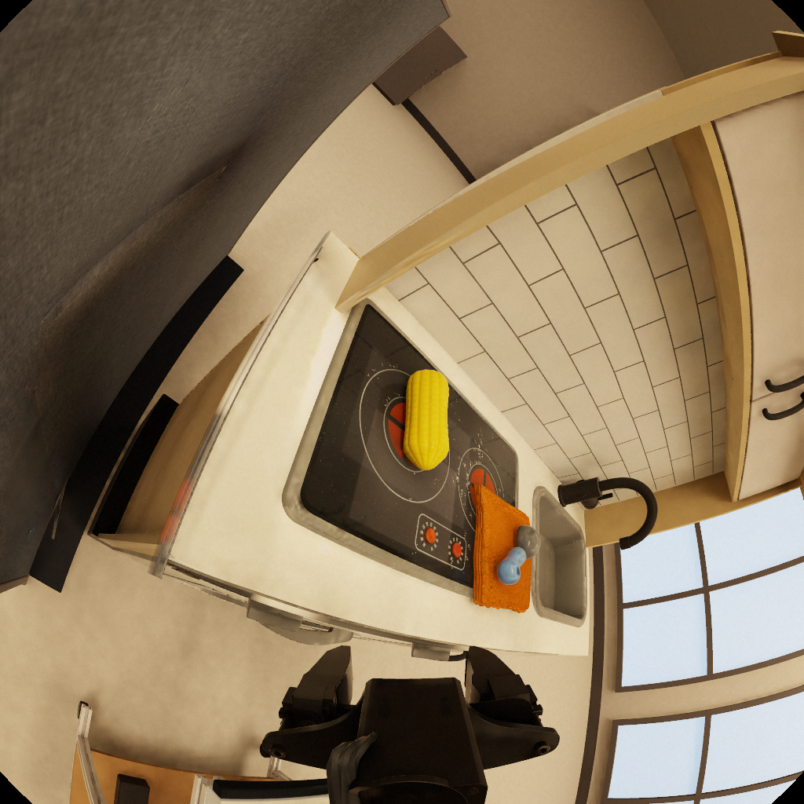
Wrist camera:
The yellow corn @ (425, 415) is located 0.17 m from the end effector's fingertips.
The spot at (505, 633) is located 0.21 m from the end effector's fingertips.
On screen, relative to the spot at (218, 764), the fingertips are higher.
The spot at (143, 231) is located 0.38 m from the end effector's fingertips.
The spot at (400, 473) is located 0.14 m from the end effector's fingertips.
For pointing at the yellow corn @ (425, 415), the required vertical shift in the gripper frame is up.
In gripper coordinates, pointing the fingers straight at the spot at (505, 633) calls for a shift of 0.10 m to the right and 0.08 m down.
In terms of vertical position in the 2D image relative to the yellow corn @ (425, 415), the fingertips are further down.
